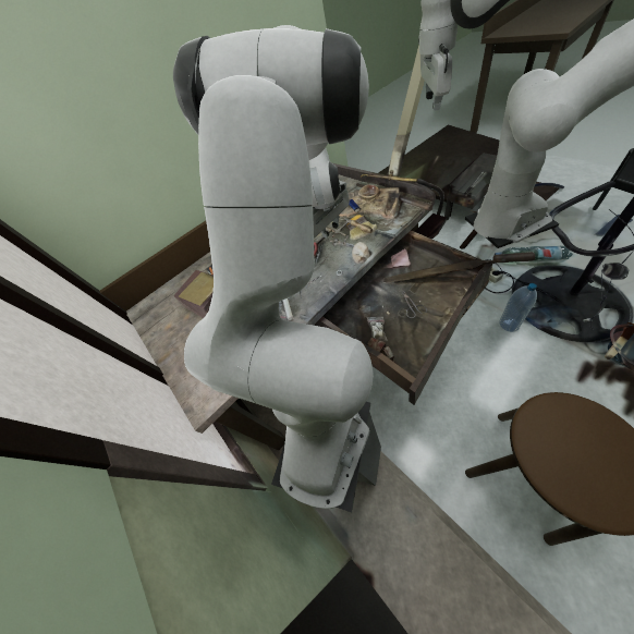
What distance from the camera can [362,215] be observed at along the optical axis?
3.250 feet

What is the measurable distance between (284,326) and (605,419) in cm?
94.4

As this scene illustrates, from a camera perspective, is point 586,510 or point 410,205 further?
point 410,205

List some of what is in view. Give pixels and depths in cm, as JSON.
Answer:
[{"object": "translucent plastic bottle", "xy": [523, 295], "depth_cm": 113.4}, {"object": "long flat brown bar", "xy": [447, 269], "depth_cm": 85.3}, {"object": "stool", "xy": [618, 495], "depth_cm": 63.4}]

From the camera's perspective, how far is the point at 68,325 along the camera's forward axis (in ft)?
1.967

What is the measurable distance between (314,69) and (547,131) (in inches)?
21.54

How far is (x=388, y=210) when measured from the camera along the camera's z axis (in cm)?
95.3

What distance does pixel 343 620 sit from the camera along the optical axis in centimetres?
60.4

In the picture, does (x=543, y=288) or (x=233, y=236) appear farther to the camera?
(x=543, y=288)

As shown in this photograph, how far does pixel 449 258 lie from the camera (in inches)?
36.14

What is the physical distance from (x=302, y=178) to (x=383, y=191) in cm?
87.9

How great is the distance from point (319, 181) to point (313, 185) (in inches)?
0.75

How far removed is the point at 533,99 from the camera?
0.490 metres

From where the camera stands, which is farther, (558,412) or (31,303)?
(558,412)

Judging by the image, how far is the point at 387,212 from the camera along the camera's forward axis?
0.951m

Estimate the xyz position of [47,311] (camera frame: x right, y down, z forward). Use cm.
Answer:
(-52.7, -2.3, 56.2)

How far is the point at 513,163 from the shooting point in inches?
24.43

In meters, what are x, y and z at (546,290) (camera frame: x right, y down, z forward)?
(1.260, -0.168, 1.374)
